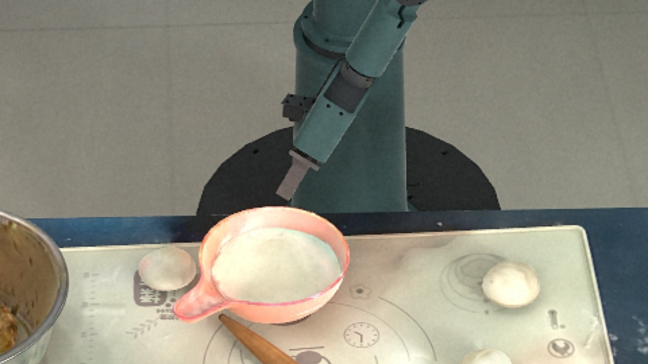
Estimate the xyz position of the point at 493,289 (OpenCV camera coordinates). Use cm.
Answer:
(19.4, 12.3, 256.7)

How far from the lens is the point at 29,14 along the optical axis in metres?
4.295

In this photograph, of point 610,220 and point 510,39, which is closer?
point 610,220

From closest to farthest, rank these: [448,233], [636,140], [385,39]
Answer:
[385,39], [448,233], [636,140]

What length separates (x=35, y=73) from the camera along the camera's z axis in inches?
163.73

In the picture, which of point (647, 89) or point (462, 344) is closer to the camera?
point (462, 344)

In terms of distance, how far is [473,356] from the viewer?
2480mm

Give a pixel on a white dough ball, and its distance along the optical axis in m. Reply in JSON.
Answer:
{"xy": [155, 270], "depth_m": 2.588}

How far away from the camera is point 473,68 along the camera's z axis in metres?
4.166

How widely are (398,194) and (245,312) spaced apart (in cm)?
81.3

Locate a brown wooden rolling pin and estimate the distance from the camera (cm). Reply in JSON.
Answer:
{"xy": [272, 359], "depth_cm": 248.7}

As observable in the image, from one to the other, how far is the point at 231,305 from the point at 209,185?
102.9cm

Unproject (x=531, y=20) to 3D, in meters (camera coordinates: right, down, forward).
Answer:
(0.395, -0.307, 4.273)

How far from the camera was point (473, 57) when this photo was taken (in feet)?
13.746

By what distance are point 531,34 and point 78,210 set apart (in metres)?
0.952

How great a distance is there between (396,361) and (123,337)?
0.311 meters

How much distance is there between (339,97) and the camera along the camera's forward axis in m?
2.454

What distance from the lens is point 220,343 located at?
2542 mm

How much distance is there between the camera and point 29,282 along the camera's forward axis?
2.558 meters

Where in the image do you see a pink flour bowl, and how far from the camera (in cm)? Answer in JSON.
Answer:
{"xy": [281, 277], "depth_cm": 256.6}
